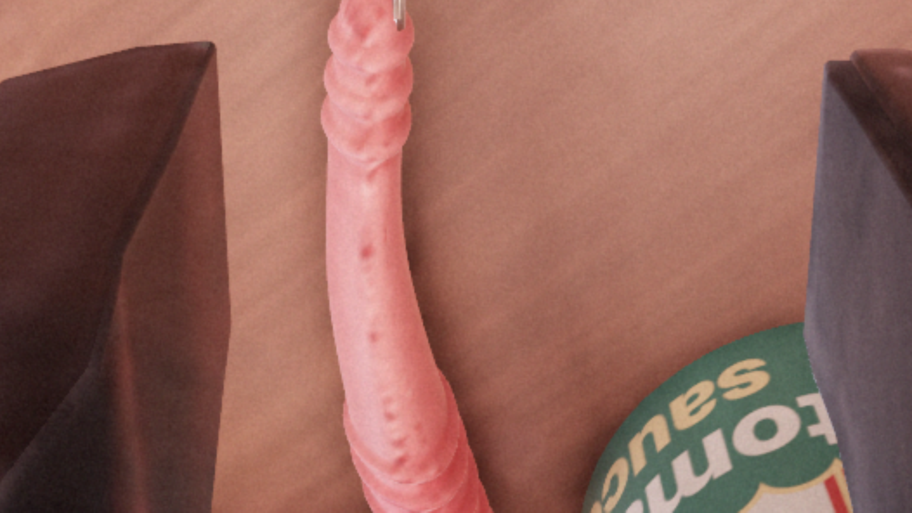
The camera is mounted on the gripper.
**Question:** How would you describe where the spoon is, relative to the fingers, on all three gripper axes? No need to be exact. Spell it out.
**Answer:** One centimetre left; five centimetres down; six centimetres forward

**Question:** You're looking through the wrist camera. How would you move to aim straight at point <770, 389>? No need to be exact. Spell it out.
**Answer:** Three centimetres right; six centimetres down

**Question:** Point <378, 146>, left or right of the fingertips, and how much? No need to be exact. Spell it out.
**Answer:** One centimetre left

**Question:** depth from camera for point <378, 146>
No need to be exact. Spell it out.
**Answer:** Sixteen centimetres

